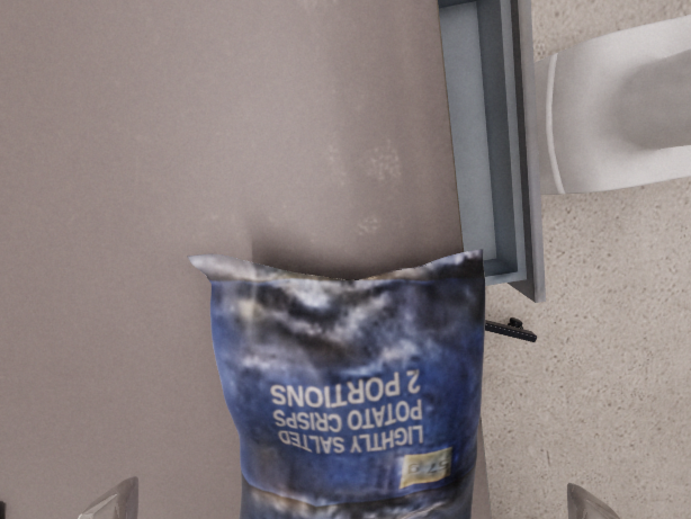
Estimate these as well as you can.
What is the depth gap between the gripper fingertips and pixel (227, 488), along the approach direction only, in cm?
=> Around 5.9cm.
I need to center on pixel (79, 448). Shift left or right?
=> Left.
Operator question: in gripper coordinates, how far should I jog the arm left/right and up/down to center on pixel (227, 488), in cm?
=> Left: 8.2cm; down: 5.1cm.
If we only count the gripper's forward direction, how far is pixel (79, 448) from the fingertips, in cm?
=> Around 5.2cm.
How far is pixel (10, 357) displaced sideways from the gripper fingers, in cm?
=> Left: 19.9cm.
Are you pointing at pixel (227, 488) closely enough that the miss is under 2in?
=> No.
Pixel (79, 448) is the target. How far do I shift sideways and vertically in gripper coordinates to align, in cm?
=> Left: 17.2cm; down: 2.2cm.
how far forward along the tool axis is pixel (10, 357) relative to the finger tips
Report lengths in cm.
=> Around 3.5cm.
